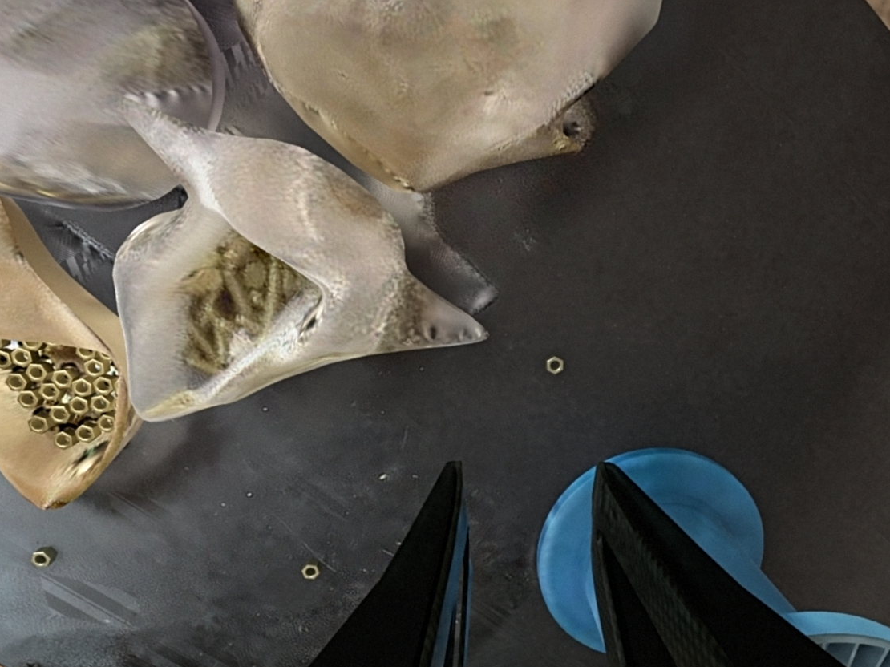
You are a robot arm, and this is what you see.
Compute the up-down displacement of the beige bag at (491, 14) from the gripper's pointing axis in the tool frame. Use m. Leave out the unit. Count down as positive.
-0.108
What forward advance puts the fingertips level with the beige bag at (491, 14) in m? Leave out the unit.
0.081
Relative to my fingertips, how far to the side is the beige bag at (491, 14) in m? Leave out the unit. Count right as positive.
-0.007
